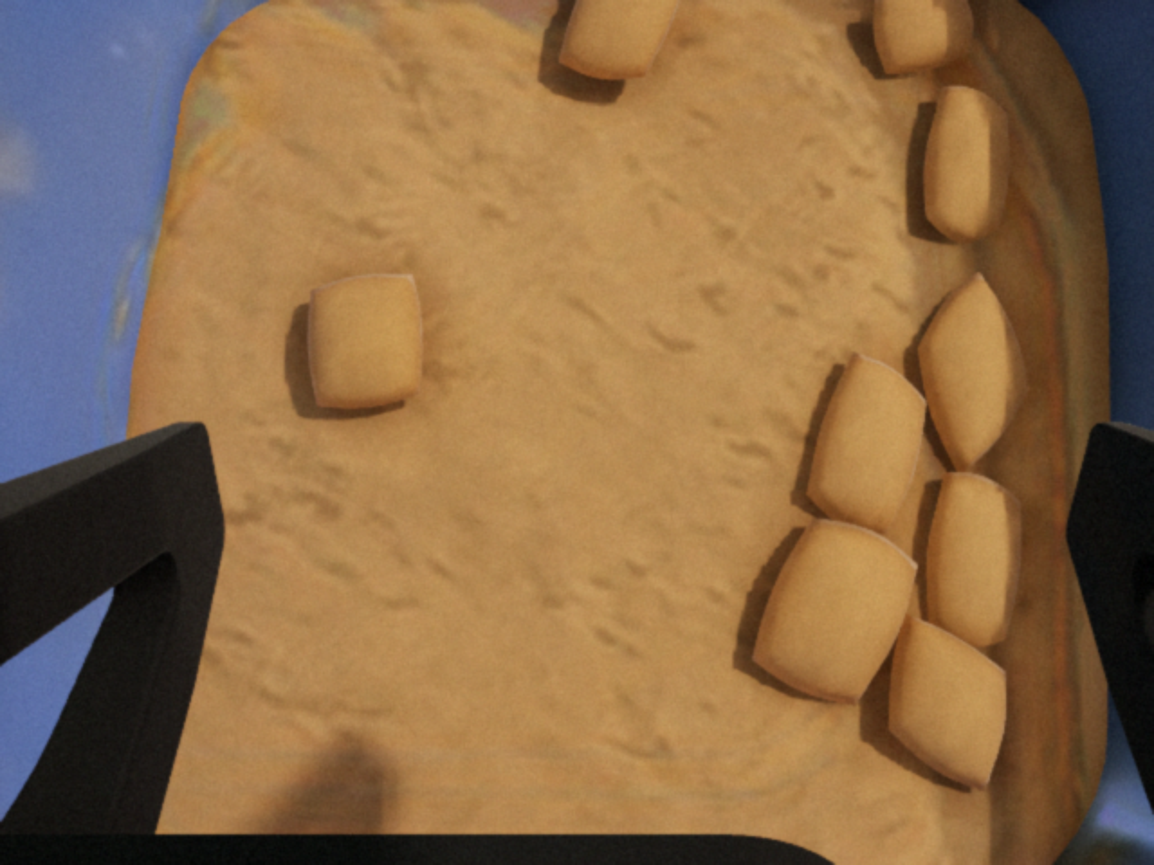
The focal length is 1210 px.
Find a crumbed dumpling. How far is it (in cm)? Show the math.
Position in the image: (348, 341)
Opposite edges: (365, 276), (365, 406)
Size in the image = 406 - 276 = 130 px
Real size: about 2.8 cm
Distance from the camera = focal length * real size / size in the image = 1210 * 2.8 / 130 = 26.1 cm
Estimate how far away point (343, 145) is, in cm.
28.4
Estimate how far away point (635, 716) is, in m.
0.258
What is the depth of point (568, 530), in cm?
26.5
